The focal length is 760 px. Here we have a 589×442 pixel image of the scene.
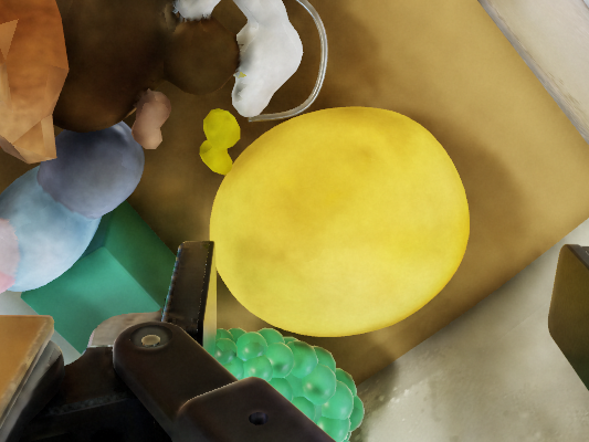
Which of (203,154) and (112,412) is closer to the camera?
(112,412)

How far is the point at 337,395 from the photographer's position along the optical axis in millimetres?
224

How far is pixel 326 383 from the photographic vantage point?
220mm

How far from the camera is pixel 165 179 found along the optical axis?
220mm

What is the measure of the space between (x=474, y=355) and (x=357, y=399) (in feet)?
0.130

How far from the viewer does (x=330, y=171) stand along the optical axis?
0.167 meters

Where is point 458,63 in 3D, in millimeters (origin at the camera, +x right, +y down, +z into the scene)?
(46, -44, 212)

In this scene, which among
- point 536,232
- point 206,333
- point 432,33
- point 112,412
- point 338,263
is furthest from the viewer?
point 536,232

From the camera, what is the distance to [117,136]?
0.178 m

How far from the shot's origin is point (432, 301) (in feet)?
0.821

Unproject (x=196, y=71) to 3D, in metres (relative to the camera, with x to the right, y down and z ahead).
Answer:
(-0.021, -0.032, 0.164)

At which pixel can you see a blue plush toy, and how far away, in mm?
(45,225), 175 mm

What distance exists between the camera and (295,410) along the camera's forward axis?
9.3 cm

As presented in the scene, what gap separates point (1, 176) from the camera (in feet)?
0.706

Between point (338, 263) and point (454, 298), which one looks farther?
point (454, 298)

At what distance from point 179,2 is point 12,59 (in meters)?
0.039

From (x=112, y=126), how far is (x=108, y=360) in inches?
2.98

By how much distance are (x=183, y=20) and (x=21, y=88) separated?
0.126 ft

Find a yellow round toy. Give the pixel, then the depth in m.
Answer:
[350, 223], 0.166 m
